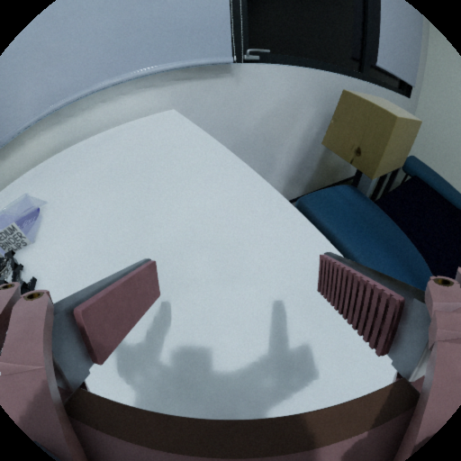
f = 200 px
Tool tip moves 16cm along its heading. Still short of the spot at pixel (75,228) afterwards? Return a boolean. false
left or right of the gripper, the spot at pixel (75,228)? Left for the spot at pixel (75,228).
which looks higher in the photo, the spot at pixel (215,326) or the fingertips The fingertips are higher in the photo.
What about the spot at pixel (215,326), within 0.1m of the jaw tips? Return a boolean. true
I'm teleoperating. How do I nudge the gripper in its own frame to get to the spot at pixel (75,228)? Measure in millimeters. Move 224mm to the left, 13mm up and 108mm forward.
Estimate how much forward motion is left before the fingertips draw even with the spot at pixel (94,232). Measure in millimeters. 100mm more.
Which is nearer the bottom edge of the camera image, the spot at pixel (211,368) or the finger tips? The spot at pixel (211,368) is nearer the bottom of the camera image than the finger tips.
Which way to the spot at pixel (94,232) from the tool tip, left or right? From what I can see, left.
